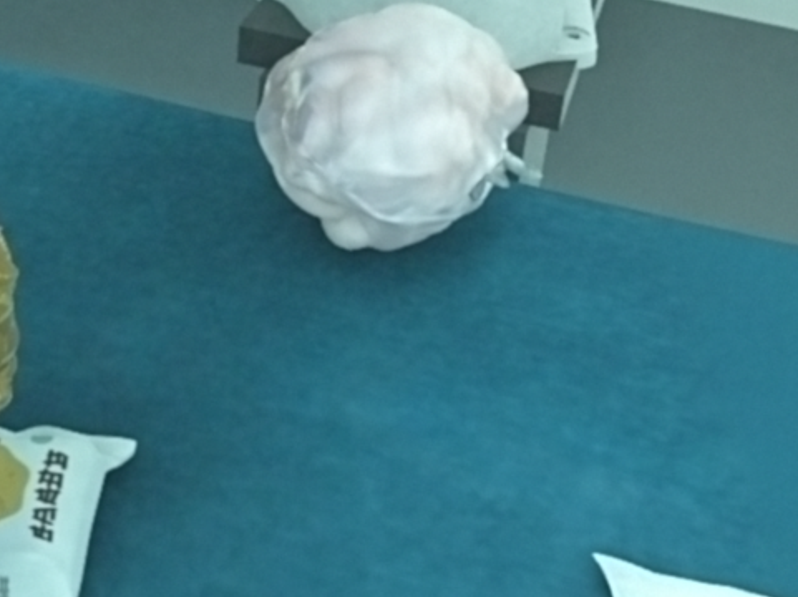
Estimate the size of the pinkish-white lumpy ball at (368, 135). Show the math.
Physical size ~ 11.1 cm
Edges: (278, 181), (509, 65)
Apparent size = sqrt((509 - 278)**2 + (181 - 65)**2) = 258 px
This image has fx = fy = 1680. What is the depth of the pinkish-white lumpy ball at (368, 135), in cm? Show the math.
Depth = focal length * physical size / apparent size = 1680 * 11.1 / 258 = 72.3 cm
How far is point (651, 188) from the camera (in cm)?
233.1
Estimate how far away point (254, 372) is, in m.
0.65
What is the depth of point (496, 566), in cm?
58.1
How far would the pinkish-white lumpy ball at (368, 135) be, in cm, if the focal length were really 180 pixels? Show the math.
Depth = focal length * physical size / apparent size = 180 * 11.1 / 258 = 7.7 cm
